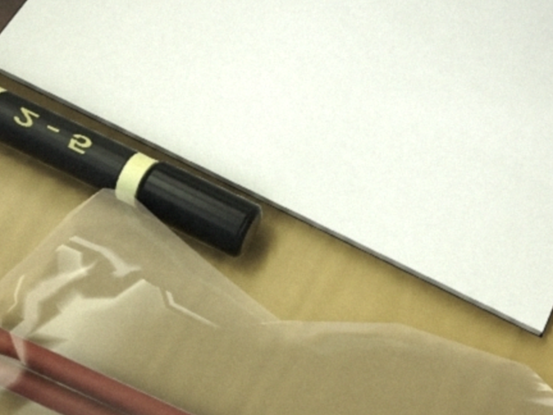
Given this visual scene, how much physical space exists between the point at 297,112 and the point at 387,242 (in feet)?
0.182

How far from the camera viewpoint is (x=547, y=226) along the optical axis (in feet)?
0.890

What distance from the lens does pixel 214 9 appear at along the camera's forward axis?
306 mm

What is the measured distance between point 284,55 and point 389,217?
70 mm

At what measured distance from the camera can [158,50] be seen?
0.982 ft

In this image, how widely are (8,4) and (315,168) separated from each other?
0.415 feet

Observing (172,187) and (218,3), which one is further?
(218,3)

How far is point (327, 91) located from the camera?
29.2 centimetres

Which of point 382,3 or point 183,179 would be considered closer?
point 183,179

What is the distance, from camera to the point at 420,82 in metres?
0.293

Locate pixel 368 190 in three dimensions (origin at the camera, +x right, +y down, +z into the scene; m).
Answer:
(0.030, -0.006, 0.277)

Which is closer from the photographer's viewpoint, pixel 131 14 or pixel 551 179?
pixel 551 179

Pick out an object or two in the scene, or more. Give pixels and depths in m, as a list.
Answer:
- black marker pen (197, 213): 0.261 m

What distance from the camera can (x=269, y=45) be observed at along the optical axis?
30.0cm

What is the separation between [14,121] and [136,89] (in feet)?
0.138

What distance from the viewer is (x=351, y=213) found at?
10.79 inches

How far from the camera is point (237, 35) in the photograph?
302 mm

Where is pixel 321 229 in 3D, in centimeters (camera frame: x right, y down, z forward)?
(1.5, 0.7, 27.6)
